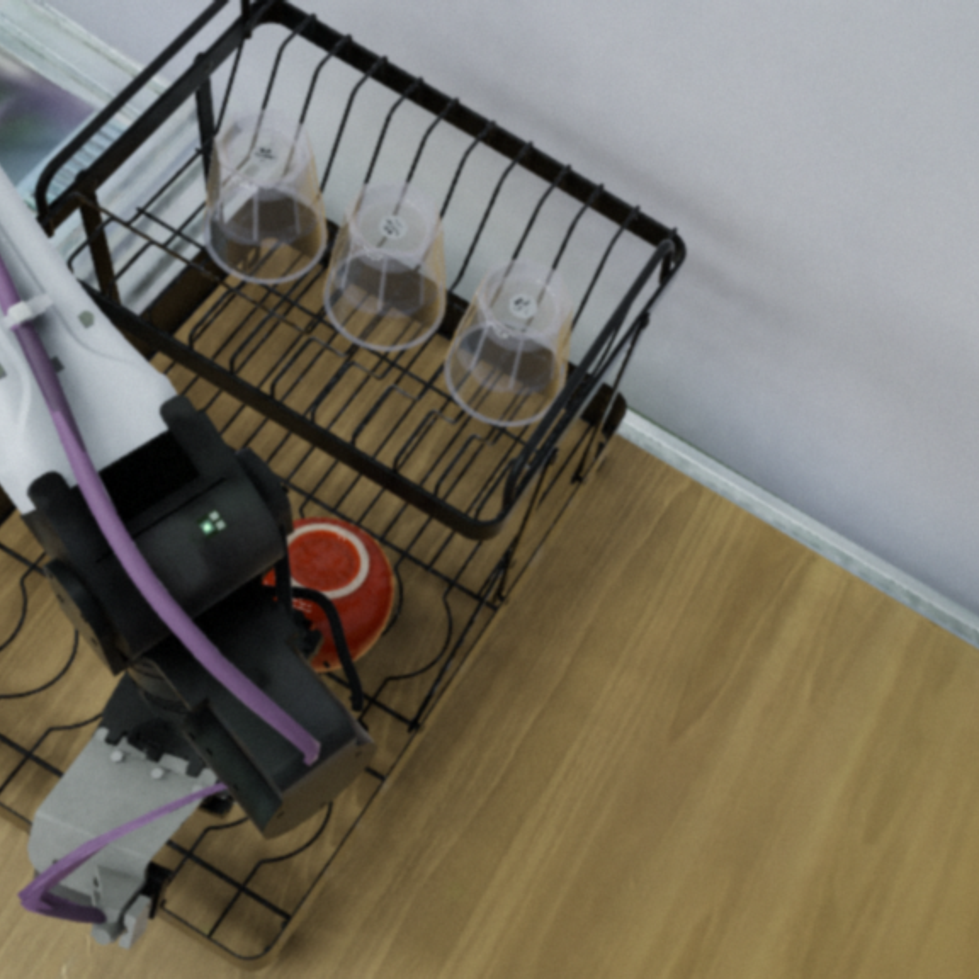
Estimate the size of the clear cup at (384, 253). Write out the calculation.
True size ≈ 8.9 cm
Edges: (384, 182), (384, 351)
Size in pixels = 351 - 182 = 169 px
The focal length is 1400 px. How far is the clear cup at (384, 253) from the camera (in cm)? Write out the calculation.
Distance = focal length × true size / size in pixels = 1400 × 8.9 / 169 = 73.7 cm
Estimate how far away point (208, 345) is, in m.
0.933
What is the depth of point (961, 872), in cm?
87.5
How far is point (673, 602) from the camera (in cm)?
91.7
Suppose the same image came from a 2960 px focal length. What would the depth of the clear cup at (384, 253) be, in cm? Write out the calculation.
Distance = focal length × true size / size in pixels = 2960 × 8.9 / 169 = 155.9 cm
